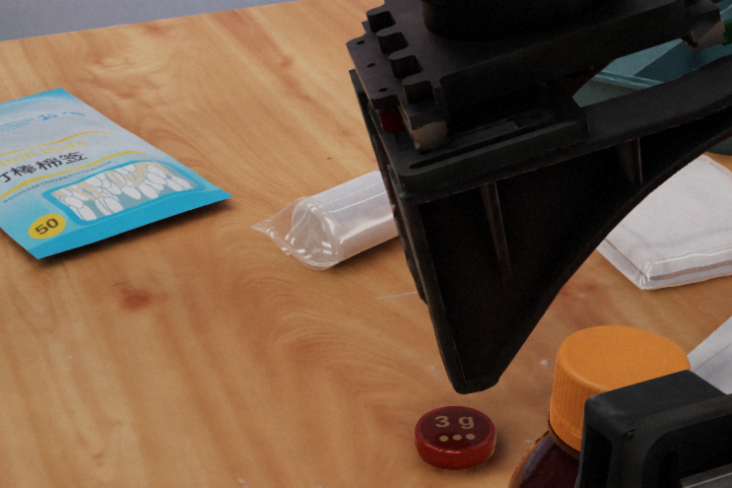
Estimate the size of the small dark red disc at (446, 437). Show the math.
True size ≈ 2.6 cm
Opposite edges: (414, 437), (495, 437)
Size in pixels = 495 − 414 = 81 px
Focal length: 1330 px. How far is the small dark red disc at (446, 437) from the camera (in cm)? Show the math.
Depth = focal length × true size ÷ size in pixels = 1330 × 2.6 ÷ 81 = 42.7 cm
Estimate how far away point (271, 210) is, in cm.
59.2
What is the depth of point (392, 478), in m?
0.417
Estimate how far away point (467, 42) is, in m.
0.353
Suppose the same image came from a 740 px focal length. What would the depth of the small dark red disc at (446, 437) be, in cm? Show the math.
Depth = focal length × true size ÷ size in pixels = 740 × 2.6 ÷ 81 = 23.8 cm
